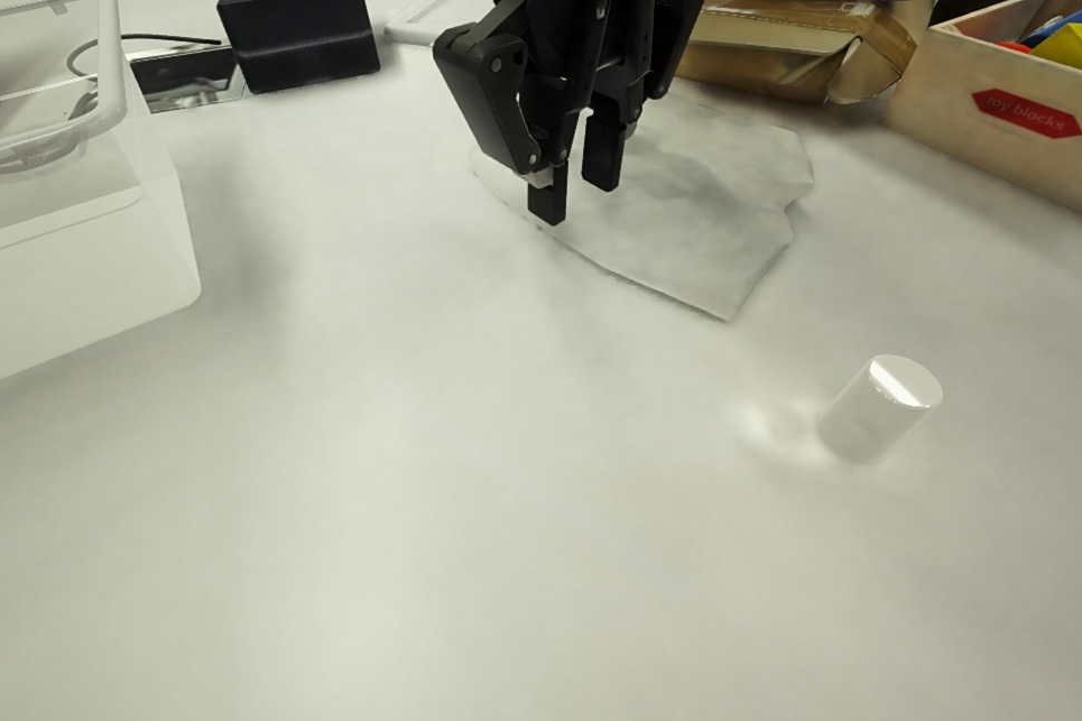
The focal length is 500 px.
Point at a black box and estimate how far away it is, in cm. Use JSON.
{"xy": [301, 28], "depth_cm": 42.1}
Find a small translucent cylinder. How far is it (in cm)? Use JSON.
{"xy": [872, 413], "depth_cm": 17.0}
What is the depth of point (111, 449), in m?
0.216
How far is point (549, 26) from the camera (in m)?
0.180
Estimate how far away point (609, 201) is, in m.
0.302
